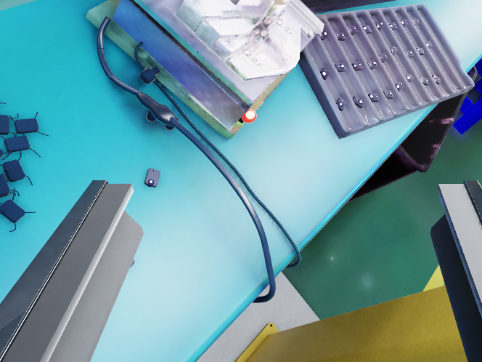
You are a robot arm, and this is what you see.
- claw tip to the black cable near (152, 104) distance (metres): 0.382
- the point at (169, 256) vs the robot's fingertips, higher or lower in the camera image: lower
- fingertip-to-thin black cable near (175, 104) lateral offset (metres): left: 0.145
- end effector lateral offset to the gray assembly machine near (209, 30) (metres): left: 0.097
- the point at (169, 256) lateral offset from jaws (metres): left: 0.132
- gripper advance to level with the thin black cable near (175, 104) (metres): 0.362
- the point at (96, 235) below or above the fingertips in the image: below
